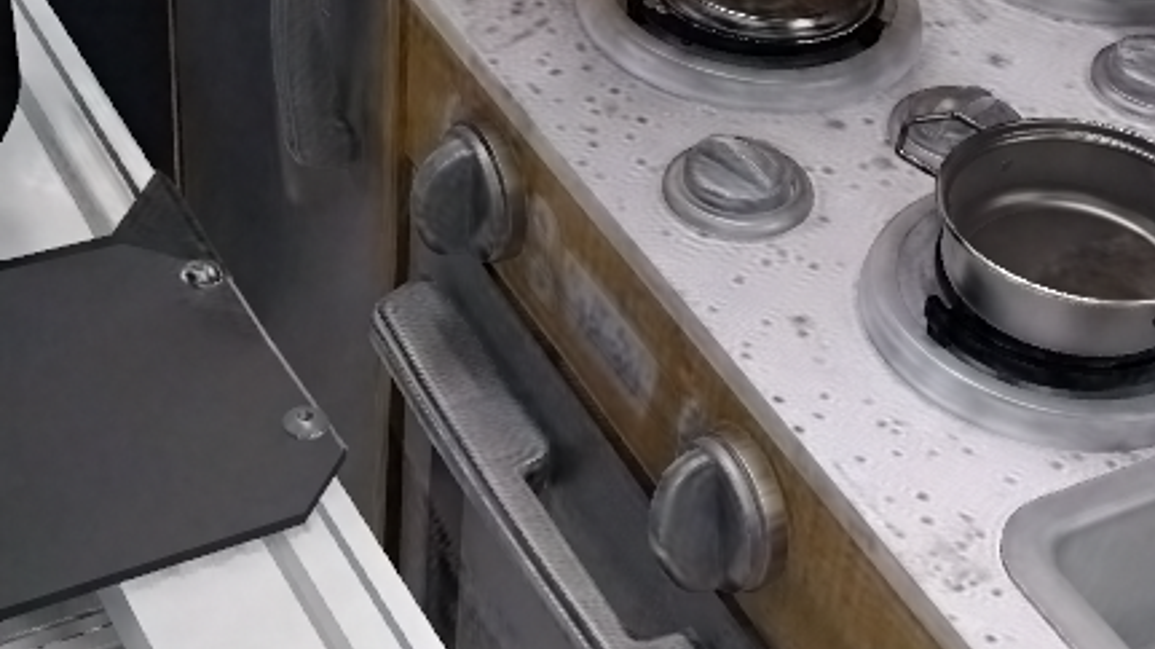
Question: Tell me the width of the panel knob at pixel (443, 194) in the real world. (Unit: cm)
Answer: Looks like 3.5 cm.

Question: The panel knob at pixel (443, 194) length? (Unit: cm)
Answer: I'd say 5.1 cm.

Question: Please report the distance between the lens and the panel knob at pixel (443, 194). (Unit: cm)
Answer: Roughly 88.0 cm from the viewpoint.

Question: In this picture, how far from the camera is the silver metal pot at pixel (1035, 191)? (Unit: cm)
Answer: 81.1 cm, roughly.

